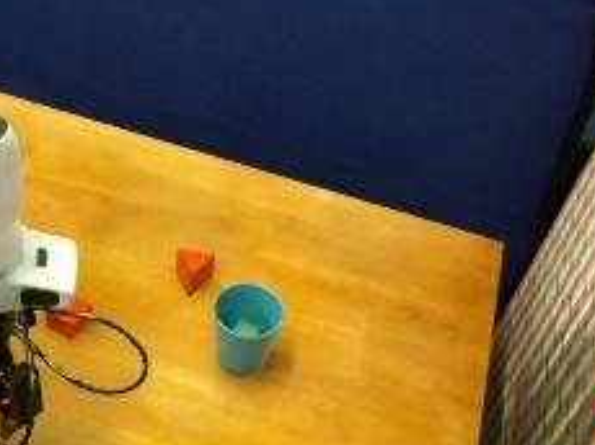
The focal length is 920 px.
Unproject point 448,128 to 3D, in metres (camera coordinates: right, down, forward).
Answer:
(0.227, -0.142, 1.372)

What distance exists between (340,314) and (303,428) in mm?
172

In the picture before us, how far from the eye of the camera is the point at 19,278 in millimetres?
755

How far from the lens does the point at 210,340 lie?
1.082 meters

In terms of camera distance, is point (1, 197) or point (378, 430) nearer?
point (1, 197)

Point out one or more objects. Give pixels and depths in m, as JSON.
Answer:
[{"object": "red triangular block", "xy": [203, 265], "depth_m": 1.108}, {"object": "blue cup", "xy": [254, 298], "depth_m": 1.050}]

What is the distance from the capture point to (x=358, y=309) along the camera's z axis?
45.40 inches

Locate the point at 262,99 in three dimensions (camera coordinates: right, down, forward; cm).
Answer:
(-5.5, -19.3, 143.1)

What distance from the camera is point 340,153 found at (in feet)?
4.775

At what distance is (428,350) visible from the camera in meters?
1.124

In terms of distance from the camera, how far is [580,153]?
1.599 metres

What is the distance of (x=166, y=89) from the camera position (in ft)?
4.819

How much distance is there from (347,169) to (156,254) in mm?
420

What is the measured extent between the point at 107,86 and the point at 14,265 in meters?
0.790

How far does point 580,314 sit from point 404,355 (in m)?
0.210

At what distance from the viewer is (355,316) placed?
1143mm
